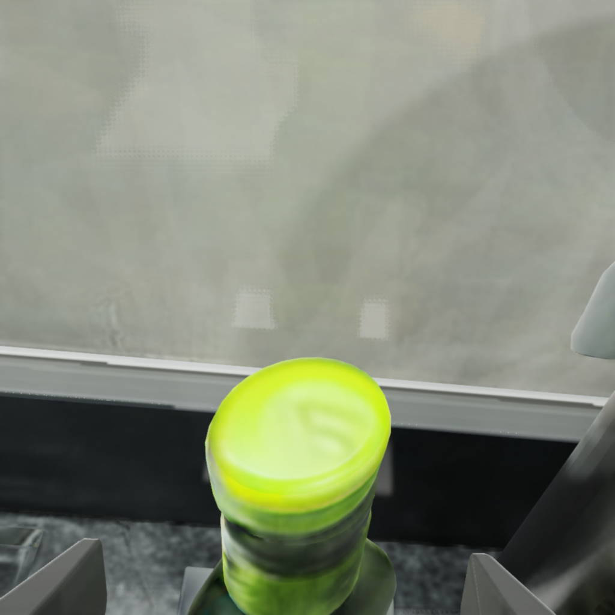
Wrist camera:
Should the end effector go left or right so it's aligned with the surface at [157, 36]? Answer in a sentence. The answer is left.
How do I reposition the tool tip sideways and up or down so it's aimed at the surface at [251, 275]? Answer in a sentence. Move 2 centimetres to the left and 0 centimetres up to align with the surface at [251, 275].
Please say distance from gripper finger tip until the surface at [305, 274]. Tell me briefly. About 13 centimetres from the surface at [305, 274].
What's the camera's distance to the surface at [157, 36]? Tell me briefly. Close to 17 centimetres.
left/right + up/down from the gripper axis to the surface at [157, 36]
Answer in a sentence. To center the surface at [157, 36] on the tool axis, the gripper moves 4 centimetres to the left and 8 centimetres up.
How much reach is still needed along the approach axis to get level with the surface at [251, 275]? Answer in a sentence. I'd say 13 centimetres.
